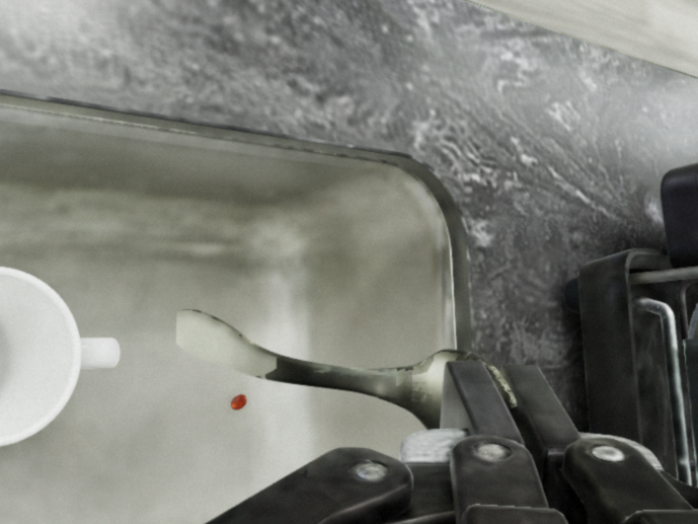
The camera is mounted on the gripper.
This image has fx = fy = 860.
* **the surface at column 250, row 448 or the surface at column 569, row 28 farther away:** The surface at column 569, row 28.
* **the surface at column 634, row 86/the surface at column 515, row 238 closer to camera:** The surface at column 515, row 238.
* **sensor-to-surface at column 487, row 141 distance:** 43.2 centimetres.
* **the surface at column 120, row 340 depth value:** 44.9 centimetres.
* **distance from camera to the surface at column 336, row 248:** 48.3 centimetres.
